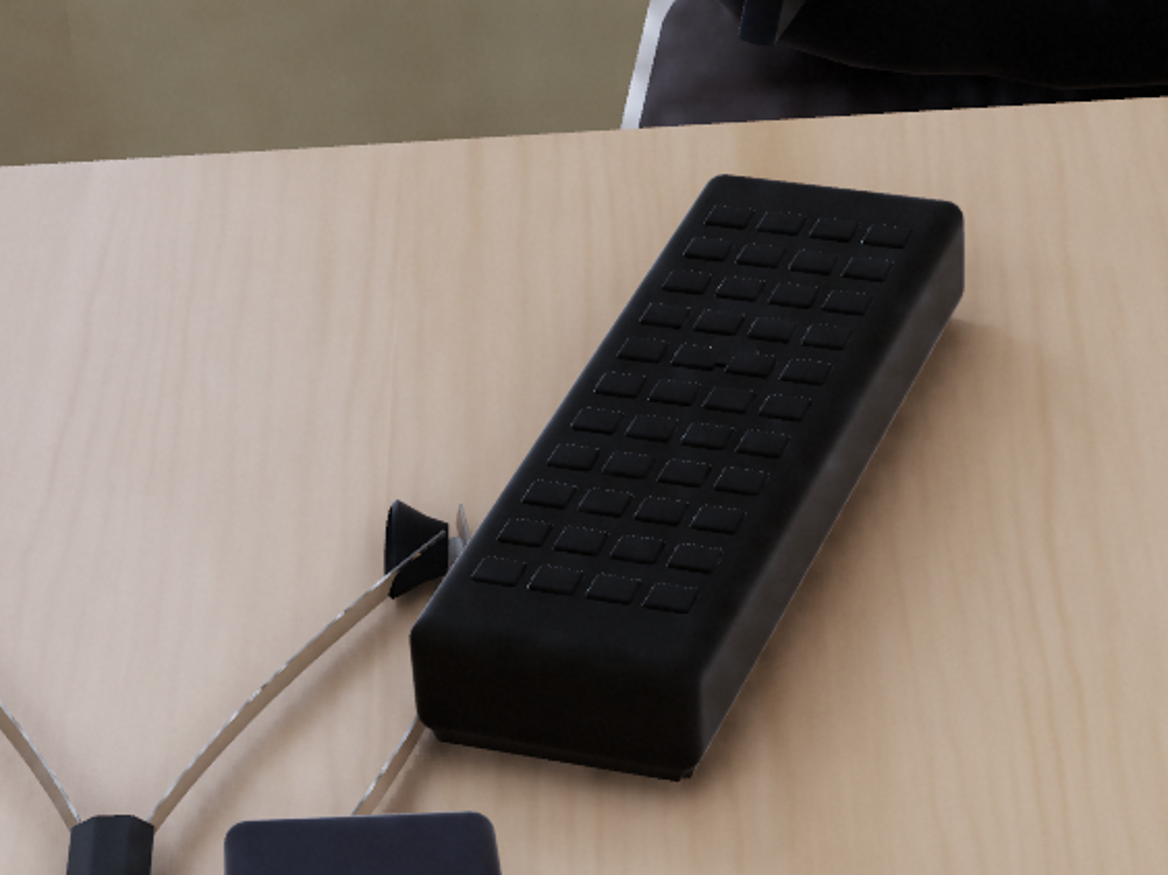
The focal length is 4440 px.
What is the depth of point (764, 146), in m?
0.949
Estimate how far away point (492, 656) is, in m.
0.775
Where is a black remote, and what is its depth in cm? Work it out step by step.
Location: (581, 608)
Edge pixels: (564, 398), (823, 543)
Span in the image = sqrt((823 - 564)**2 + (543 - 398)**2) = 297 px
Actual span ~ 5.6 cm
Depth = focal length * actual span / span in the image = 4440 * 5.6 / 297 = 83.7 cm
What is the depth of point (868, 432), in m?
0.837
